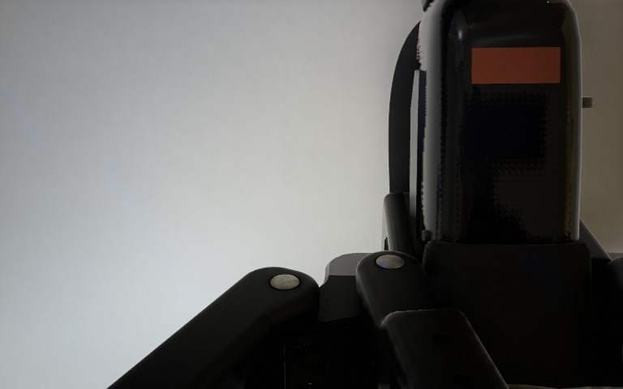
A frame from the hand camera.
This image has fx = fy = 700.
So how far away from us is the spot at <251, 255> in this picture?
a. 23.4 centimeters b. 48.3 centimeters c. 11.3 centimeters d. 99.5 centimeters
a. 23.4 centimeters
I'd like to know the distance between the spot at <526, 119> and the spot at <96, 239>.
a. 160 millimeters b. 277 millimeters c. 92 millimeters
a. 160 millimeters
